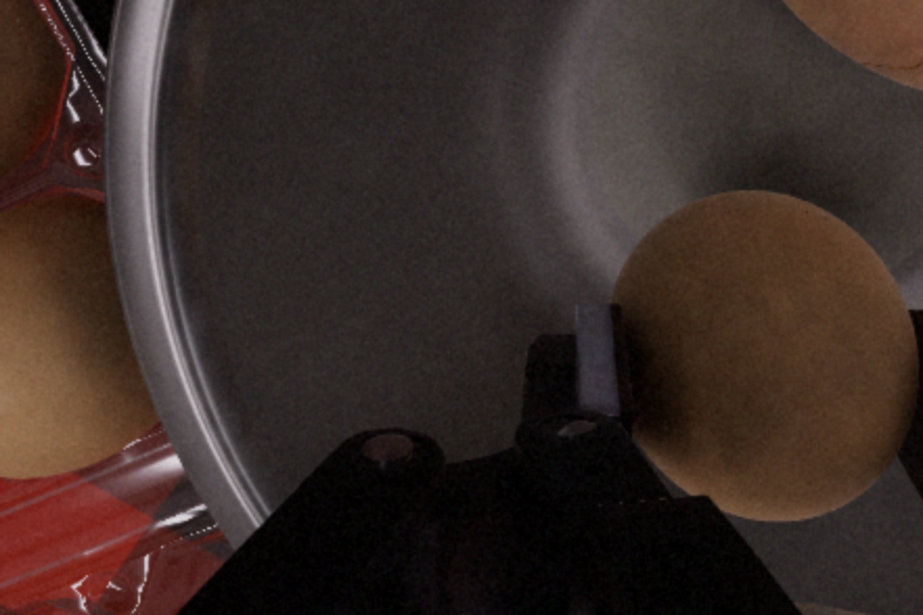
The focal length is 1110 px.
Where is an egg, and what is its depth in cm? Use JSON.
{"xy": [788, 367], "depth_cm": 13.5}
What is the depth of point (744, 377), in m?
0.136
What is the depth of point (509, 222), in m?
0.211
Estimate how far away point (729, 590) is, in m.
0.088
